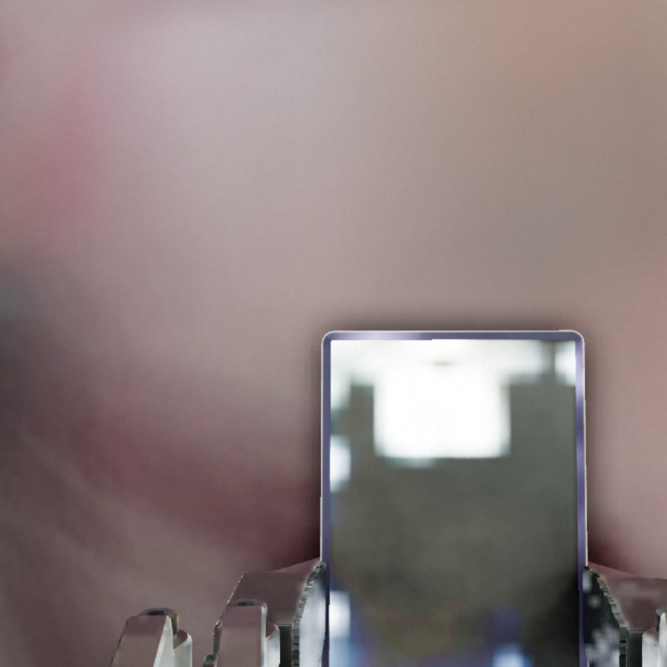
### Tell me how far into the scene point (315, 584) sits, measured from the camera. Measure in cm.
It's about 20.4 centimetres away.

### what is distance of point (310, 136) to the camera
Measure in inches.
I'd say 9.9 inches.

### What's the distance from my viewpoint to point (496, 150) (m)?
0.247 metres or so.

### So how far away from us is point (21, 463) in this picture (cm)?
I'd say 25.0 centimetres.

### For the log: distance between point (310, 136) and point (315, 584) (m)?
Just about 0.100 metres.

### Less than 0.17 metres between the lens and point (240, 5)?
No

